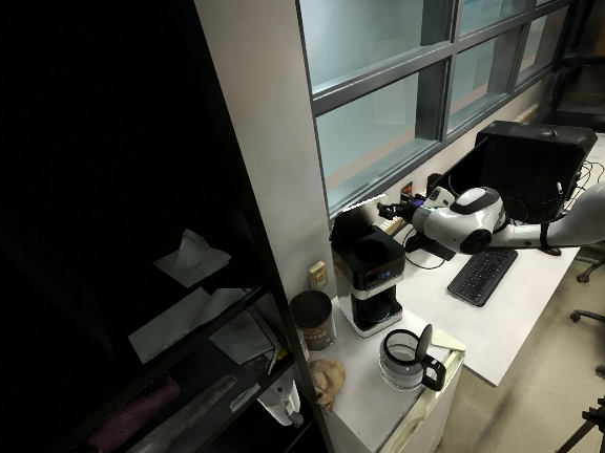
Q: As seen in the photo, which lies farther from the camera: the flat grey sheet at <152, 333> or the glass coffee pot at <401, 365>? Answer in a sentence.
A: Given the flat grey sheet at <152, 333> and the glass coffee pot at <401, 365>, the farther one from the lens is the glass coffee pot.
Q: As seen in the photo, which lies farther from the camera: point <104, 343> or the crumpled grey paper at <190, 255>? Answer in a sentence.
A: Given point <104, 343> and the crumpled grey paper at <190, 255>, the farther one from the lens is the crumpled grey paper at <190, 255>.
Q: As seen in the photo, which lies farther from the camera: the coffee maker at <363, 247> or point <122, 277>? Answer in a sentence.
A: Given the coffee maker at <363, 247> and point <122, 277>, the farther one from the lens is the coffee maker at <363, 247>.
